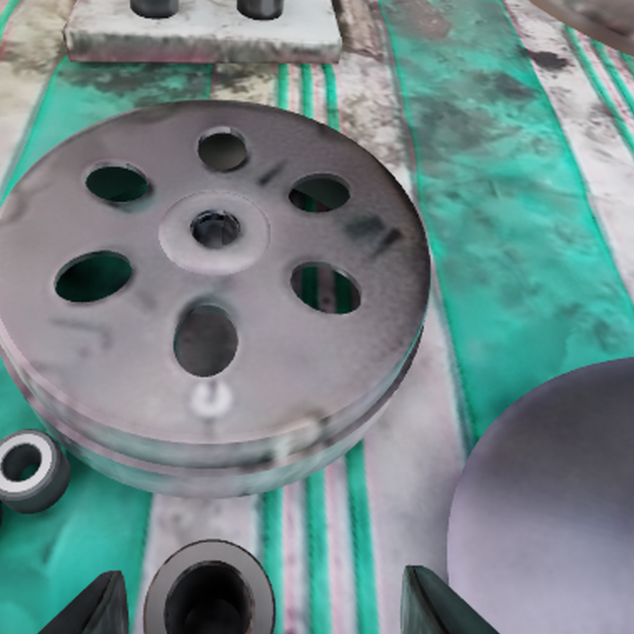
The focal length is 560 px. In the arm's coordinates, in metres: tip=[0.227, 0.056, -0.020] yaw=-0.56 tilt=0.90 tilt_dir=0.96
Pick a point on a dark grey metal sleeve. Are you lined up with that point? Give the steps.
Dark grey metal sleeve: at (234, 571)
Spot straight below the gripper: (254, 619)
Offset right in the image ≈ -0.004 m
Offset up in the image ≈ 0.008 m
Image right, in the arm's axes = (cos(yaw), sin(yaw)) = (cos(-0.56), sin(-0.56)) = (0.847, -0.531)
Image up, in the arm's axes = (-sin(yaw), cos(yaw)) = (0.531, 0.847)
Move = offset right * image right + offset up * image up = -0.004 * (0.847, -0.531) + 0.008 * (0.531, 0.847) = (0.001, 0.009) m
New position = tip + move = (0.227, 0.056) + (0.001, 0.009) = (0.228, 0.065) m
Length of the move = sqrt(0.001^2 + 0.009^2) = 0.009 m
Lined up (within 0.02 m)? 0.009 < 0.02, so yes
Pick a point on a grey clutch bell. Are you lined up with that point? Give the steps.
Grey clutch bell: at (281, 417)
Spot straight below the gripper: (254, 619)
Offset right in the image ≈ 0.007 m
Offset up in the image ≈ 0.043 m
Image right, in the arm's axes = (cos(yaw), sin(yaw)) = (cos(-0.56), sin(-0.56)) = (0.847, -0.531)
Image up, in the arm's axes = (-sin(yaw), cos(yaw)) = (0.531, 0.847)
Move = offset right * image right + offset up * image up = 0.007 * (0.847, -0.531) + 0.043 * (0.531, 0.847) = (0.029, 0.033) m
New position = tip + move = (0.227, 0.056) + (0.029, 0.033) = (0.256, 0.089) m
Length of the move = sqrt(0.029^2 + 0.033^2) = 0.044 m
Lined up (within 0.02 m)? 0.044 >= 0.02, so no
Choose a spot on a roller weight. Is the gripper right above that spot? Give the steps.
Roller weight: at (14, 459)
Spot straight below the gripper: (254, 619)
Offset right in the image ≈ -0.064 m
Offset up in the image ≈ 0.041 m
Image right, in the arm's axes = (cos(yaw), sin(yaw)) = (cos(-0.56), sin(-0.56)) = (0.847, -0.531)
Image up, in the arm's axes = (-sin(yaw), cos(yaw)) = (0.531, 0.847)
Move = offset right * image right + offset up * image up = -0.064 * (0.847, -0.531) + 0.041 * (0.531, 0.847) = (-0.032, 0.069) m
New position = tip + move = (0.227, 0.056) + (-0.032, 0.069) = (0.195, 0.125) m
Length of the move = sqrt((-0.032)^2 + 0.069^2) = 0.076 m
Lined up (within 0.02 m)? 0.076 >= 0.02, so no
